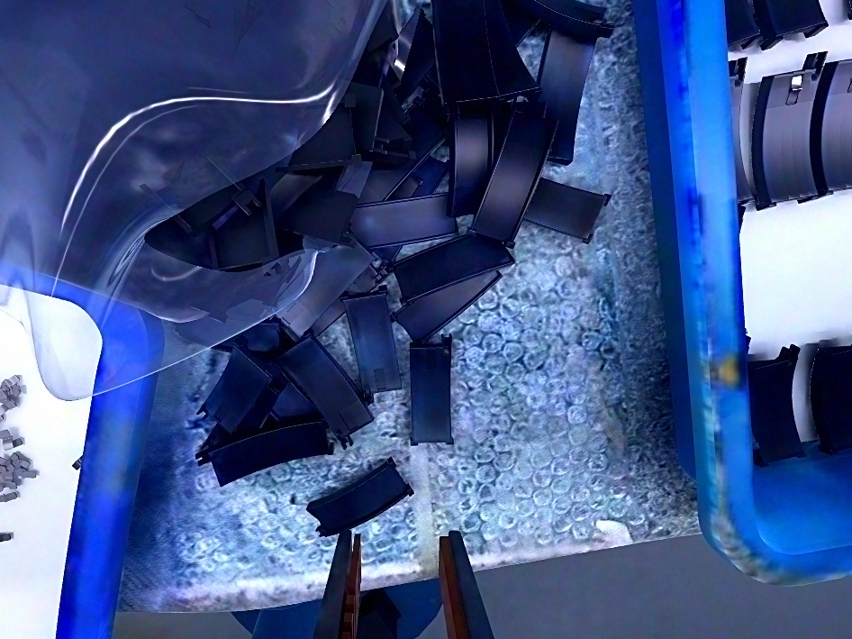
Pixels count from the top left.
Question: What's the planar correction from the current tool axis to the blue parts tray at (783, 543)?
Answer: right: 15.6 cm, then down: 2.0 cm

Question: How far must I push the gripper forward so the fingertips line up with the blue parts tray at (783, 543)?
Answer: approx. 2.2 cm

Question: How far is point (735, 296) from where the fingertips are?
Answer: approx. 14.6 cm

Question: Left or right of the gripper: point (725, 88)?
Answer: right

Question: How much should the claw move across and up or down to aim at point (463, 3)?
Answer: right: 2.4 cm, then up: 19.0 cm

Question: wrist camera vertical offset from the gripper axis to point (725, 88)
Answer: up: 15.1 cm

